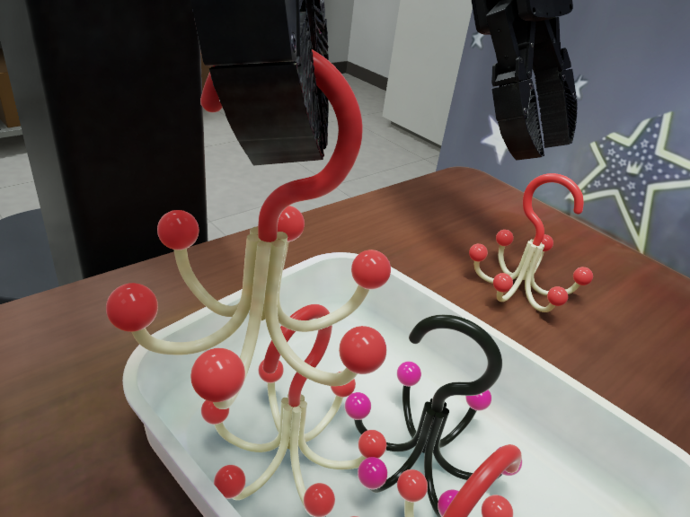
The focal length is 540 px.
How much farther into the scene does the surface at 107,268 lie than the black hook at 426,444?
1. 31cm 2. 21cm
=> 2. 21cm
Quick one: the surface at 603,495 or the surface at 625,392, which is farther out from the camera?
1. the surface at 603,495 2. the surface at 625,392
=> 2. the surface at 625,392
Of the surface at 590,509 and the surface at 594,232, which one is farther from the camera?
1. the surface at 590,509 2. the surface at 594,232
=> 2. the surface at 594,232
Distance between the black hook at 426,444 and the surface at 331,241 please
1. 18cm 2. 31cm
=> 2. 31cm
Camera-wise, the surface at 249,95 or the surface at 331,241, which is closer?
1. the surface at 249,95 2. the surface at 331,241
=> 1. the surface at 249,95
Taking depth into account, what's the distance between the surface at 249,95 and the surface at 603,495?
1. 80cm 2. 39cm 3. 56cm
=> 2. 39cm
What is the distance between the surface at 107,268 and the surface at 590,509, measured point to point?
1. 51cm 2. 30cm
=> 1. 51cm
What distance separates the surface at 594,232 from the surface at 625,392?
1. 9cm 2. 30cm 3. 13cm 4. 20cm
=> 2. 30cm
